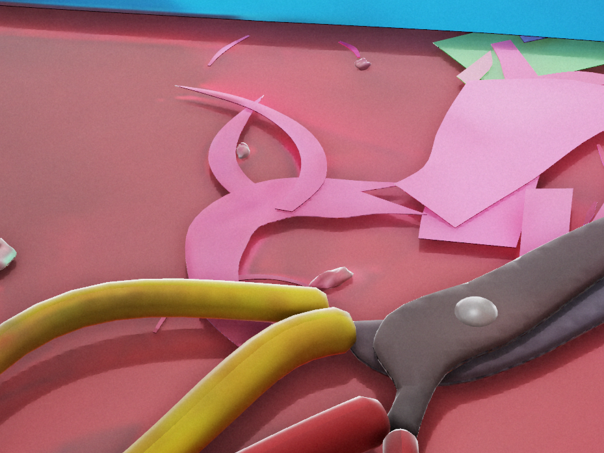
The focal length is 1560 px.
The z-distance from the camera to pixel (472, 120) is 38 cm.
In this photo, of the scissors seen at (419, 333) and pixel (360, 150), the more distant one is pixel (360, 150).
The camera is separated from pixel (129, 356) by 33 cm.
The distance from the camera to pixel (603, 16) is 41 cm.
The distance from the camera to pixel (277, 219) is 36 cm.
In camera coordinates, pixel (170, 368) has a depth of 32 cm.
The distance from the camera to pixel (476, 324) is 32 cm.
